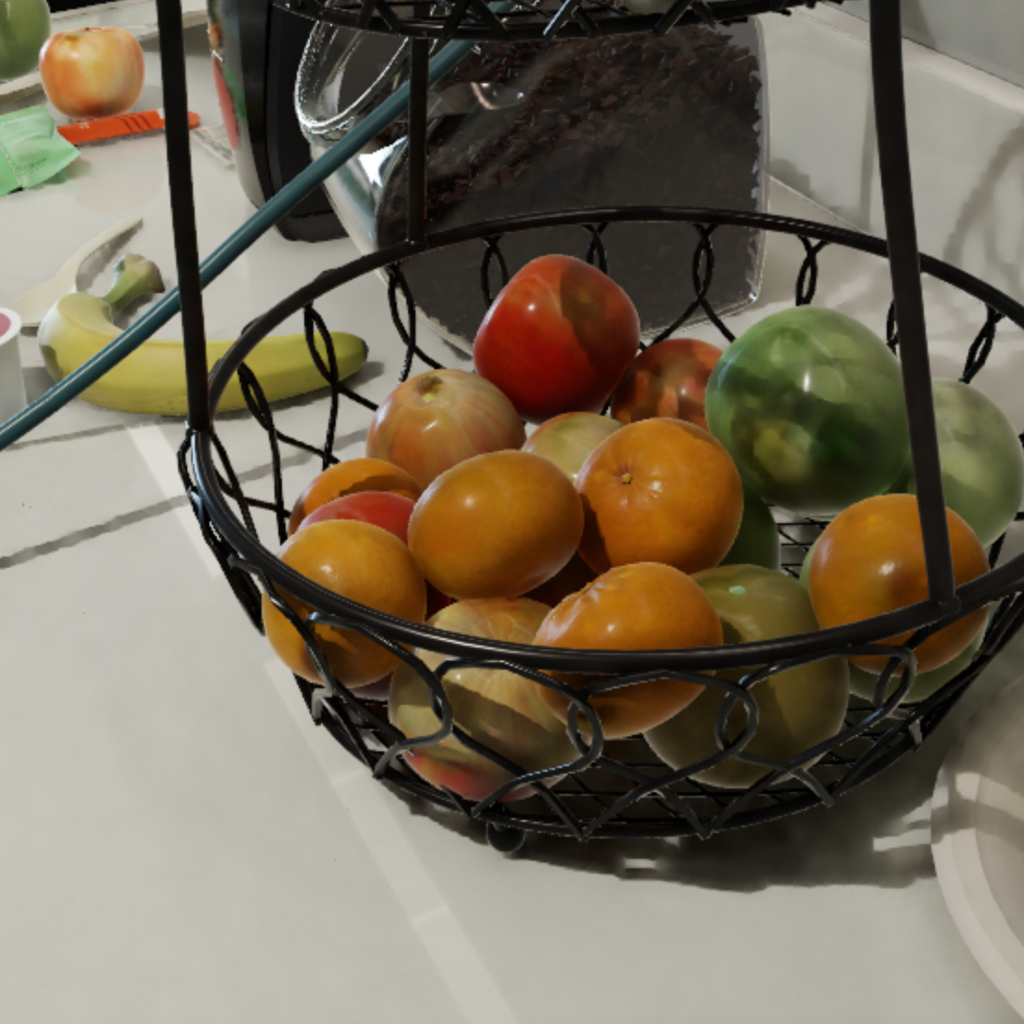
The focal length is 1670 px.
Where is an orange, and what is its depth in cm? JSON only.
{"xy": [533, 512], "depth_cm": 50.1}
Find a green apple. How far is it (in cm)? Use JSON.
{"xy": [2, 21], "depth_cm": 116.4}
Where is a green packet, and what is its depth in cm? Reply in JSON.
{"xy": [28, 145], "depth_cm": 105.3}
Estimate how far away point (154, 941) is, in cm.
51.5
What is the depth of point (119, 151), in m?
1.08
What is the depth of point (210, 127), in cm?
109.4
